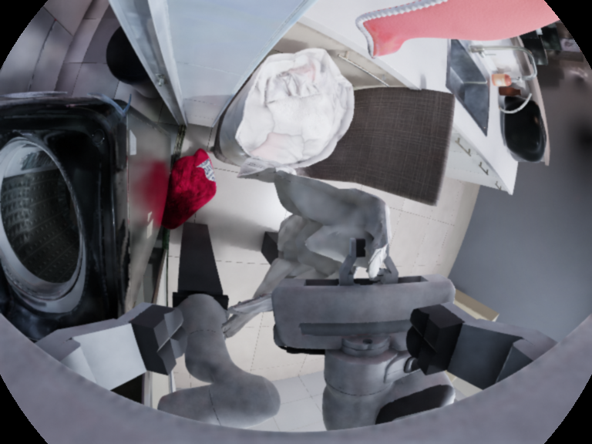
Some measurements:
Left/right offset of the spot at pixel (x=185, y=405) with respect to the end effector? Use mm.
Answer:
Measured left/right from the fingertips, the spot at pixel (x=185, y=405) sits 199 millimetres left.
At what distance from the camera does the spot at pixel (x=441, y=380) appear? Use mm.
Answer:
Looking through the camera, the spot at pixel (x=441, y=380) is about 191 millimetres away.
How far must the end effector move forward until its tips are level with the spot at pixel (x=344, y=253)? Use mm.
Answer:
Along where the gripper points, the separation between its tips and the spot at pixel (x=344, y=253) is 209 millimetres.
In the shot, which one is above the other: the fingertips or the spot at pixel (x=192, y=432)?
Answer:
In the shot, the fingertips are above the spot at pixel (x=192, y=432).
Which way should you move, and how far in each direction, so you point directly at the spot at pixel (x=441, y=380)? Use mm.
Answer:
Relative to where the gripper currently aims, the spot at pixel (x=441, y=380) lies 175 millimetres right and 166 millimetres down.
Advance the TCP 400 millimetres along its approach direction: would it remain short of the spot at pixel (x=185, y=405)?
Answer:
no
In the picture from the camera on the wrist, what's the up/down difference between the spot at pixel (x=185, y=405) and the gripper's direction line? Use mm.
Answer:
In the wrist view, the vertical jog that puts the tool tip in line with the spot at pixel (x=185, y=405) is 312 millimetres down.
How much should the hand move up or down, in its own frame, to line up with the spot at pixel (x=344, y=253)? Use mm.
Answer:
For the arm to point straight at the spot at pixel (x=344, y=253), its up/down shift in gripper coordinates is 22 millimetres down.
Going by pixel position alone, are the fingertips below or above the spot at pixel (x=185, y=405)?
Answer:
In the photo, the fingertips are above the spot at pixel (x=185, y=405).
